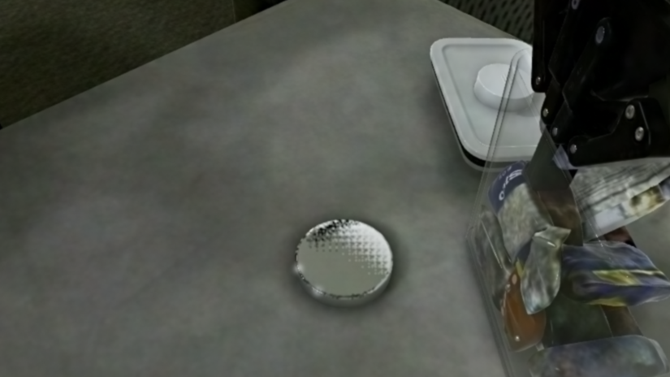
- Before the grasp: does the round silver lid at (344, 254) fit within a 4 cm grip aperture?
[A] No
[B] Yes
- [A]
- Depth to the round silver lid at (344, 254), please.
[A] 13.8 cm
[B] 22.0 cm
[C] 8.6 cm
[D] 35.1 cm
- [D]
